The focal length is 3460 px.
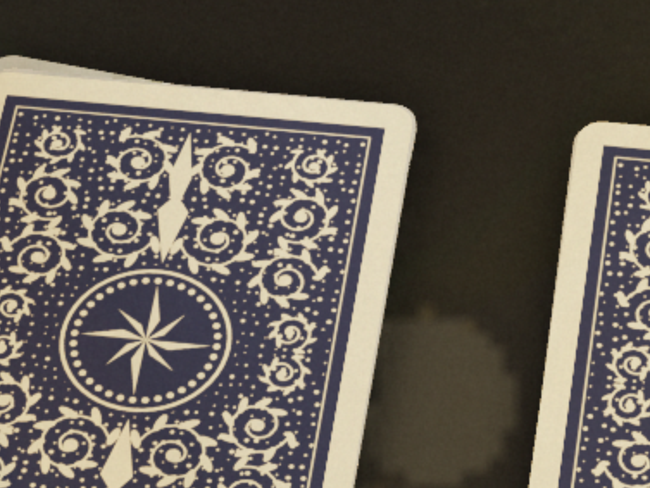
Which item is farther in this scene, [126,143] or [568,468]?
[126,143]

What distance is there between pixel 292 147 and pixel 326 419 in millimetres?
46

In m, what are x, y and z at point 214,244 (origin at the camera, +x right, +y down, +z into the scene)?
(-0.015, 0.000, 0.483)

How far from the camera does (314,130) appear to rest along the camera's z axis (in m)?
0.493

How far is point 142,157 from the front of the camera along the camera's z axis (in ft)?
1.614

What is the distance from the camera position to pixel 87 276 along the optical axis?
48.0cm

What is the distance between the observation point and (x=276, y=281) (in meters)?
0.478

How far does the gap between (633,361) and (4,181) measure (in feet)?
0.307

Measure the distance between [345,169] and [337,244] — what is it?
0.013 meters

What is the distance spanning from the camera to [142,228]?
1.590 ft

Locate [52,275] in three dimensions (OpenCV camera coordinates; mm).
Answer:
(-38, 4, 481)

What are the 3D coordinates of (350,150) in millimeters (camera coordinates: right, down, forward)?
(4, -13, 491)

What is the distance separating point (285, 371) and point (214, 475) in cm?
1.9

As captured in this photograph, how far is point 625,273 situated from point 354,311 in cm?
3.8

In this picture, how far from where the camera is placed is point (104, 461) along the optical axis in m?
0.462

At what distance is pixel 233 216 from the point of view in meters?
0.485

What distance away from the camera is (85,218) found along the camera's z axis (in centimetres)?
48.6

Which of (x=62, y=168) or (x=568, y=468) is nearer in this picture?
(x=568, y=468)

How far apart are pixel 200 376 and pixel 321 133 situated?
0.044 m

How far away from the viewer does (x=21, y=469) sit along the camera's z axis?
0.462 m
